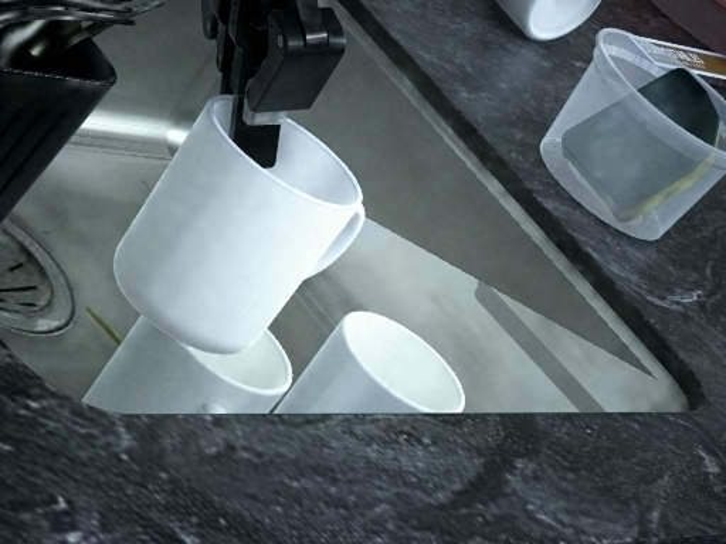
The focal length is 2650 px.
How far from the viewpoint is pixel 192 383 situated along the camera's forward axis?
4.041 feet

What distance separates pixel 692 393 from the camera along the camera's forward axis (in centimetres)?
143.2

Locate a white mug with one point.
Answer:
(295, 213)

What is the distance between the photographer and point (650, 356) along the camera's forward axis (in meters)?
1.454

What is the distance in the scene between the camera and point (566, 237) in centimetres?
149.1

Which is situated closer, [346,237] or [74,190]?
[346,237]

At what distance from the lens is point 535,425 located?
4.130ft

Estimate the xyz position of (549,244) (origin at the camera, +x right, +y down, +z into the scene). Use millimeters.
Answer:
(105, -16, 1496)

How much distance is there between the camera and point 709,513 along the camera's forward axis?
4.275ft

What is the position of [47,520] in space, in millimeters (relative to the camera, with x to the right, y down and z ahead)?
(-112, 88, 942)

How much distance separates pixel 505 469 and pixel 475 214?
346 mm

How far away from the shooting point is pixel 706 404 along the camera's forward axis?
1.414 m

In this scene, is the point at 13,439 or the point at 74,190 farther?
the point at 74,190

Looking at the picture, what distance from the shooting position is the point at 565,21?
173.6 centimetres

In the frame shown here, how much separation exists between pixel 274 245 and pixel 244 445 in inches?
3.72

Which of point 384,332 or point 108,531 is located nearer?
point 108,531

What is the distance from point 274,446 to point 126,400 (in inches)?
7.06

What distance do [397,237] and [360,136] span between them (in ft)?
0.220
